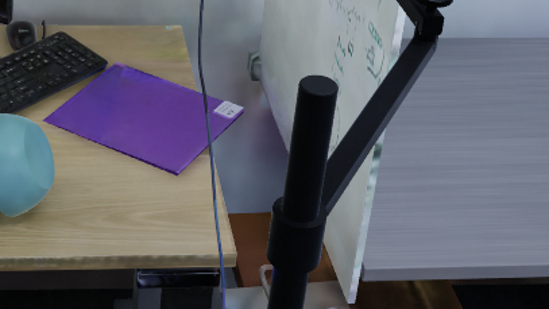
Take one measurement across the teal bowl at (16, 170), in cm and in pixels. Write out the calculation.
True size ≈ 15.9 cm
Opposite edges: (4, 113), (28, 210)
Size in pixels = √((28 − 4)² + (210 − 113)²) = 100 px
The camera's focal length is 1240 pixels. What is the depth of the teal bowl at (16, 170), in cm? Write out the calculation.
Distance = focal length × true size ÷ size in pixels = 1240 × 15.9 ÷ 100 = 197.2 cm
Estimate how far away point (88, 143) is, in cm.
221.6
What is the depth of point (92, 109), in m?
2.299
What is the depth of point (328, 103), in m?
0.862
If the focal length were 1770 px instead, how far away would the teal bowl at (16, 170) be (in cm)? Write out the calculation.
Distance = focal length × true size ÷ size in pixels = 1770 × 15.9 ÷ 100 = 281.4 cm
